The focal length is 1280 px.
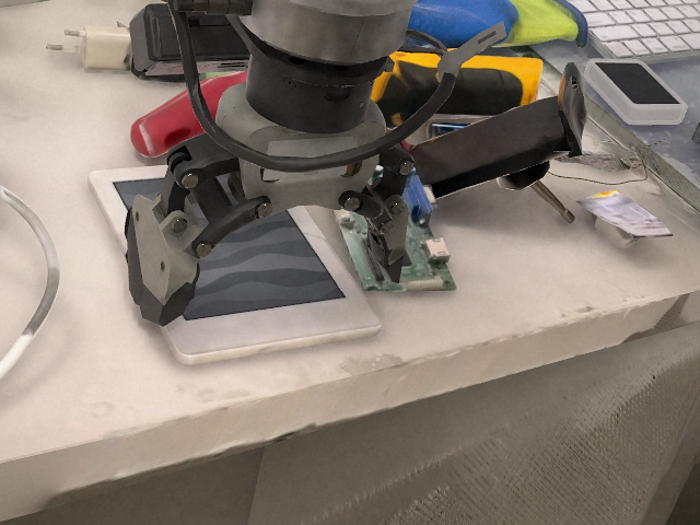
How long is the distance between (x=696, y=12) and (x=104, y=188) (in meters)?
0.564

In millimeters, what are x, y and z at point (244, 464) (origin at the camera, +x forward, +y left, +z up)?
(1406, 116, -222)

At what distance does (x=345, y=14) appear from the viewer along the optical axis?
0.521 metres

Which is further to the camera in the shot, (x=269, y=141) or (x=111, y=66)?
(x=111, y=66)

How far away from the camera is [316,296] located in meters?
0.668

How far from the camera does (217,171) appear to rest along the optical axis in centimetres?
57.6

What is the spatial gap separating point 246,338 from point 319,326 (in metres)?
0.041

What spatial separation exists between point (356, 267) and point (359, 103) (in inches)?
5.99

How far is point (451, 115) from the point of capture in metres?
0.831

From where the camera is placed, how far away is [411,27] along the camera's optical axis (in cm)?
86.4

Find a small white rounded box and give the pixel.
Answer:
(605, 86)

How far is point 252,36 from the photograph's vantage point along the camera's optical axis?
21.97 inches

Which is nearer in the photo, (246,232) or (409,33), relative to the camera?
(409,33)

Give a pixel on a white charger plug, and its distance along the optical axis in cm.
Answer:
[118, 53], 82.3 cm

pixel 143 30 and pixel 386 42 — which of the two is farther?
pixel 143 30

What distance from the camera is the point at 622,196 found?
0.787 m

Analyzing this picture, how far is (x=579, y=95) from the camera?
0.748 m

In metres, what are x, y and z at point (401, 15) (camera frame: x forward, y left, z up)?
(0.541, -0.022, 0.105)

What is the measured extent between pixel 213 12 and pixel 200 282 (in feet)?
0.561

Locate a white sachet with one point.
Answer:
(609, 210)
